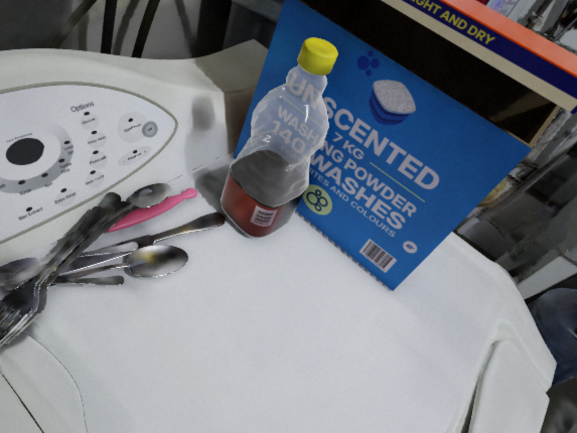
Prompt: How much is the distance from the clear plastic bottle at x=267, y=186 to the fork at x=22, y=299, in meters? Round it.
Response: 0.26 m

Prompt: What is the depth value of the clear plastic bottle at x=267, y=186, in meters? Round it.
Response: 0.47 m

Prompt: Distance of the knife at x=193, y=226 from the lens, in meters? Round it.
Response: 0.50 m

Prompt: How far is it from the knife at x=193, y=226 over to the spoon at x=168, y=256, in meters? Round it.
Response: 0.05 m

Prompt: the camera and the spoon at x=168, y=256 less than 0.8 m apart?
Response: yes

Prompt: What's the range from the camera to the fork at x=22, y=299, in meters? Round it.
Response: 0.37 m

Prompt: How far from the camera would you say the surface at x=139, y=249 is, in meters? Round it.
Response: 0.46 m

